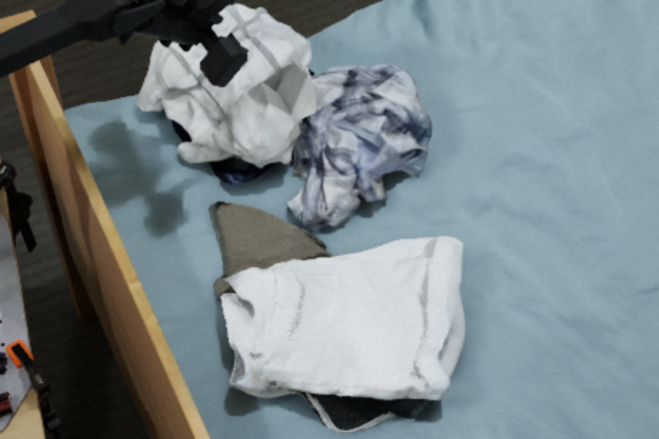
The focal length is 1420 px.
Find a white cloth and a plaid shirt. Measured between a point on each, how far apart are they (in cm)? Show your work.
White cloth: pixel (313, 341), depth ~ 204.9 cm
Plaid shirt: pixel (353, 106), depth ~ 223.0 cm
Offset in the image plane ~ 35.3 cm
Depth offset = 223.0 - 204.9 = 18.1 cm
Straight-line distance = sqrt(offset in the image plane**2 + depth offset**2) = sqrt(35.3**2 + 18.1**2) = 39.7 cm
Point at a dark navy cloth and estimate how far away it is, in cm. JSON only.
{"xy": [228, 173], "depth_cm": 223.8}
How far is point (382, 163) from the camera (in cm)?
219.7
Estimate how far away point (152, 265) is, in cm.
216.2
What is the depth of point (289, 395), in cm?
206.9
